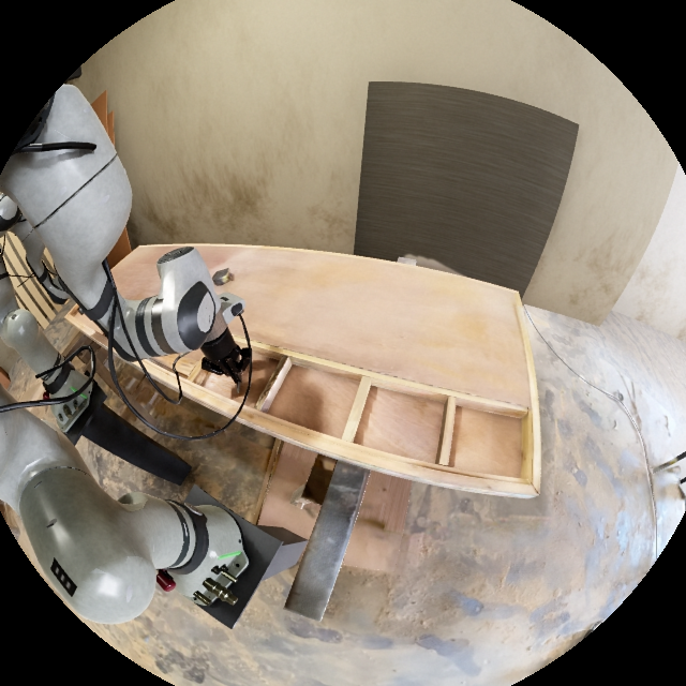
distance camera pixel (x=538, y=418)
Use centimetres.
49.0
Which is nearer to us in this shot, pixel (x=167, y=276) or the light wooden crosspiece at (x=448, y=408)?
pixel (x=167, y=276)
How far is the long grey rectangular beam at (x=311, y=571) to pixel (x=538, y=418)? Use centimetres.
59.9
